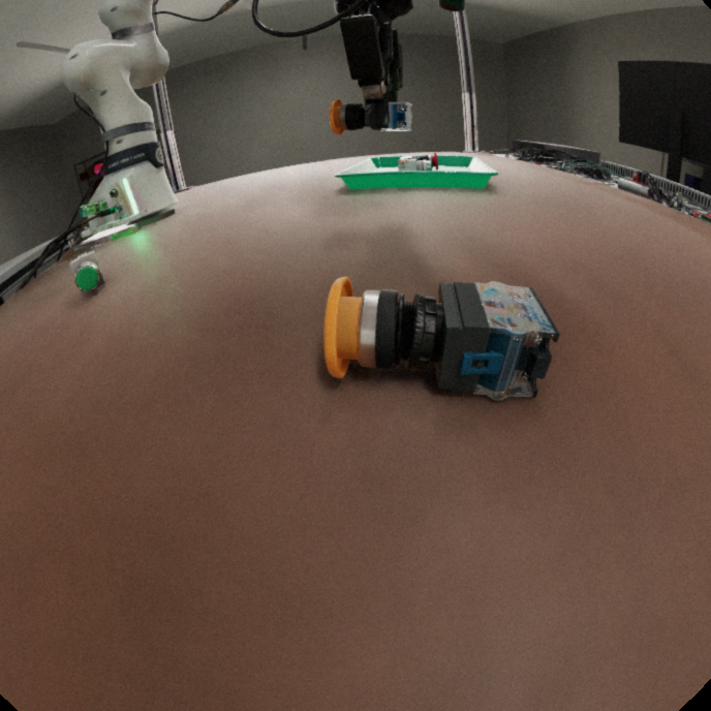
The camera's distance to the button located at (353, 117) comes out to 27.0 centimeters.
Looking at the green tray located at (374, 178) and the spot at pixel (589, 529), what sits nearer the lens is the spot at pixel (589, 529).
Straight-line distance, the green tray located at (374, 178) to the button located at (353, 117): 19.9 centimeters.
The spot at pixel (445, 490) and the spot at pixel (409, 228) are 25.2 centimeters apart.
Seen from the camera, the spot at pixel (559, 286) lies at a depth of 18.2 centimeters.
